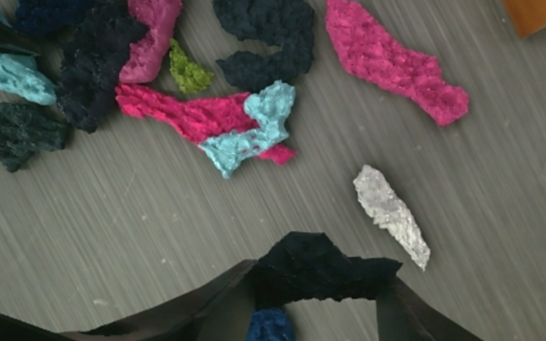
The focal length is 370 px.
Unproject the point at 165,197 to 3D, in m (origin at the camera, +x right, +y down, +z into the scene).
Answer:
(-0.077, 0.020, 0.274)

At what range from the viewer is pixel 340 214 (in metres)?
0.257

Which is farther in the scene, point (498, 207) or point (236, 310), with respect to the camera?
point (498, 207)

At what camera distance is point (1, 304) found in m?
0.292

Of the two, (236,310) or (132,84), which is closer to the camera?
(236,310)

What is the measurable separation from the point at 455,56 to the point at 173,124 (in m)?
0.201

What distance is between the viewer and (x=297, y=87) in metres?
0.260

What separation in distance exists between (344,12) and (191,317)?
0.734 feet

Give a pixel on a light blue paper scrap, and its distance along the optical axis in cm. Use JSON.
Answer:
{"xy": [7, 72], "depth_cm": 26.6}

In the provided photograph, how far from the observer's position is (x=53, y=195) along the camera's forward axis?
285mm

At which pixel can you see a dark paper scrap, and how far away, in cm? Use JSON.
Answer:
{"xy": [255, 2], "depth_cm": 25.5}

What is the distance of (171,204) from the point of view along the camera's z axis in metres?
0.274

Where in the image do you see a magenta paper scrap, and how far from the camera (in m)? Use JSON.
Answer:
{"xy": [226, 118], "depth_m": 0.252}

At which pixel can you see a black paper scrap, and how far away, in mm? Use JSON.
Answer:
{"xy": [302, 253], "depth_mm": 118}

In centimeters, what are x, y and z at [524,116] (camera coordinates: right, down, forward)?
(17.5, -3.8, 23.9)

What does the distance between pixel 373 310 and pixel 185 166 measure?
0.561 ft

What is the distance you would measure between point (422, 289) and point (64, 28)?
12.49 inches

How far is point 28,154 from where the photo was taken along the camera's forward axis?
0.276 meters

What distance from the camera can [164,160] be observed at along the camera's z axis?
0.898 feet

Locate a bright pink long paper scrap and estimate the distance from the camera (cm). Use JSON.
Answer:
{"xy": [352, 44], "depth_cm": 24.5}

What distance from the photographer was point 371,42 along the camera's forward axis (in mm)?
242
